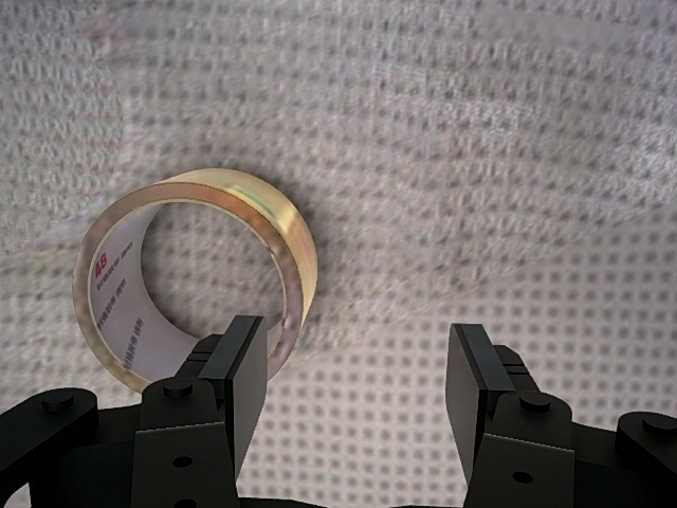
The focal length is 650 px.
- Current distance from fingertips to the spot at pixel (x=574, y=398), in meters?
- It measures 0.18 m.
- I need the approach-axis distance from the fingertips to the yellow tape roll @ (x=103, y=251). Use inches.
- Around 4 in to go.
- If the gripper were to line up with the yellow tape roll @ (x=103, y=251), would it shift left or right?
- Left for the yellow tape roll @ (x=103, y=251).
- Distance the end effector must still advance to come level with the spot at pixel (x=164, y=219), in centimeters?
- Around 14 cm forward.
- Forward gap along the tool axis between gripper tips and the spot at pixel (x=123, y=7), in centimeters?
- Roughly 14 cm.
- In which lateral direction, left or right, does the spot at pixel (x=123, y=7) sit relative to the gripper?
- It's left for the spot at pixel (x=123, y=7).
